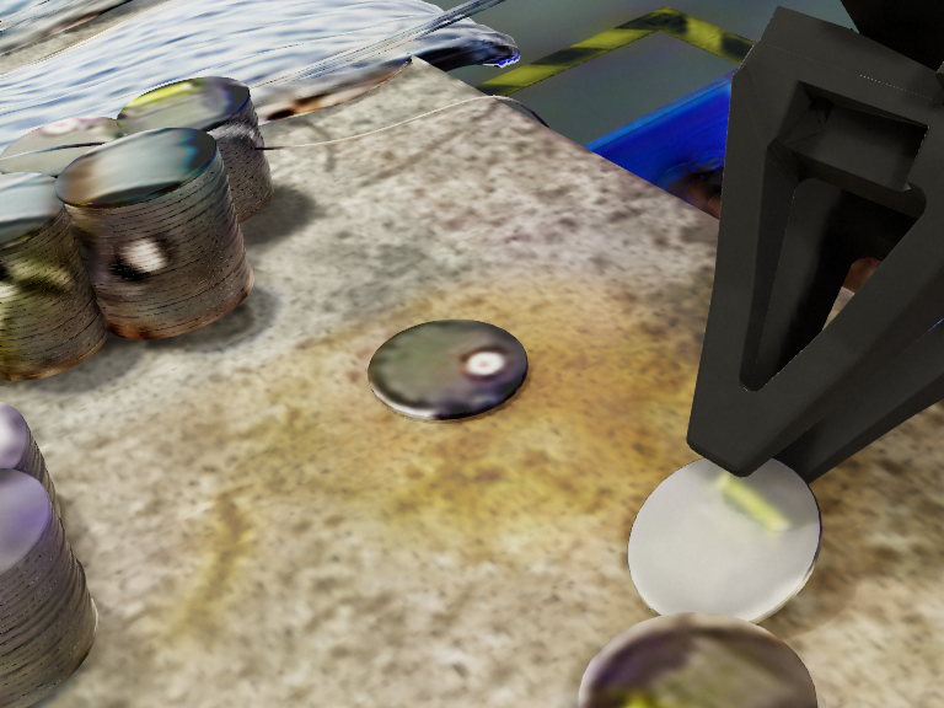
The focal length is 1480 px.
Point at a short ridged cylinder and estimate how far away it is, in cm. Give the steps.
Pixel: (138, 169)
Edge pixels: (54, 188), (217, 147)
Apparent size = √((217 - 54)² + (188 - 147)²) = 168 px
Real size ≈ 4.2 cm
Distance from the camera = focal length · real size / apparent size = 1480 · 4.2 / 168 = 37.0 cm
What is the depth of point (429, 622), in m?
0.291
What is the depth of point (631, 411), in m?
0.336
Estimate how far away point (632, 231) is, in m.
0.397
